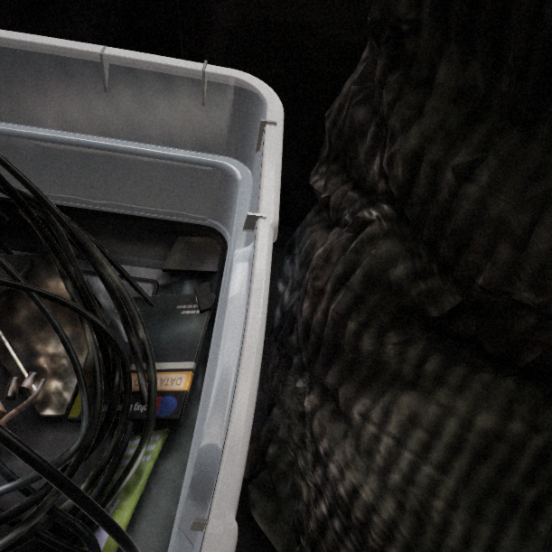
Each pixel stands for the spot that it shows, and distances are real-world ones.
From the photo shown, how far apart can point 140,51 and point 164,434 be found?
45.0cm

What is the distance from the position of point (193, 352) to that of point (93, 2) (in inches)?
9.56

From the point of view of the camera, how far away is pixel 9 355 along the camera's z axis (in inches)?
14.64

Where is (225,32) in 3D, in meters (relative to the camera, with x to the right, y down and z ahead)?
(-0.035, -0.167, 0.397)

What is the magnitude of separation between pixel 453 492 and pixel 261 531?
0.433 ft

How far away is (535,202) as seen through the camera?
8.14 inches

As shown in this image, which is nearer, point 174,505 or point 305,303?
point 305,303

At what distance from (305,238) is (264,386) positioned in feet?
0.290

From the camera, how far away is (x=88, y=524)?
0.304 metres

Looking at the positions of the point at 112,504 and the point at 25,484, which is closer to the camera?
the point at 25,484

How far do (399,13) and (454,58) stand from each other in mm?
27

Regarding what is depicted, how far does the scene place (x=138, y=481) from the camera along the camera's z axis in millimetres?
324

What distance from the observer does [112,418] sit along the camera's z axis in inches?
12.83

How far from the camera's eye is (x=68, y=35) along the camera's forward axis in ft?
1.298

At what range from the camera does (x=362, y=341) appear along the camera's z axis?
10.46 inches

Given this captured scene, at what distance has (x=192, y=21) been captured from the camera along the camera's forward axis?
1.337 feet

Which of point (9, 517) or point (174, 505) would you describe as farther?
point (174, 505)

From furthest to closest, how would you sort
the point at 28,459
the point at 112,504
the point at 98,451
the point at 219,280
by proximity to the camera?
1. the point at 219,280
2. the point at 98,451
3. the point at 112,504
4. the point at 28,459

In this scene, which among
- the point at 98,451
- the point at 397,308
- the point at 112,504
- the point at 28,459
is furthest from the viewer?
the point at 98,451

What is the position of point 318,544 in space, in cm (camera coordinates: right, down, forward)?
(2.2, 13.7, 29.4)

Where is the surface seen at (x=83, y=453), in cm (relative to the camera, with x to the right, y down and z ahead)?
(-10.3, 9.5, 30.8)

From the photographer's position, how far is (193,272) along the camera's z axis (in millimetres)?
422

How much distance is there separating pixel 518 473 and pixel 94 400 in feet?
0.720
